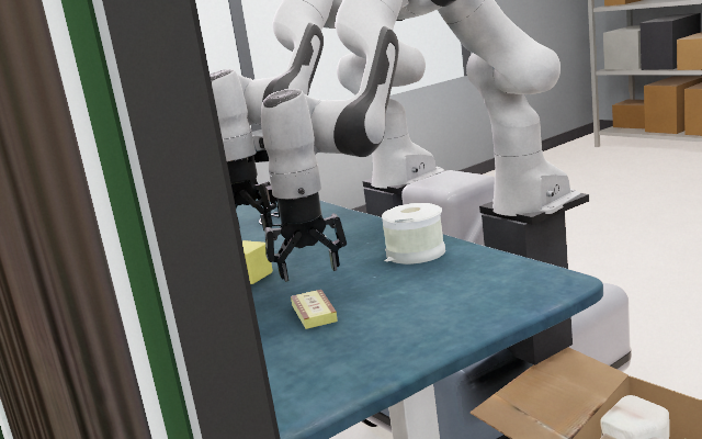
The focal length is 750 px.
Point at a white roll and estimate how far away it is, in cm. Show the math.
Position in the image: (418, 225)
Opposite edges: (385, 235), (442, 232)
Span in pixels = √((442 - 385)² + (235 - 232)²) = 57 px
Real span ≈ 12.2 cm
Depth = focal length · real span / span in pixels = 750 · 12.2 / 57 = 160.5 cm
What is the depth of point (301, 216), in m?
1.32
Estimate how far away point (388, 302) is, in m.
1.42
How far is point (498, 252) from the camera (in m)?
1.58
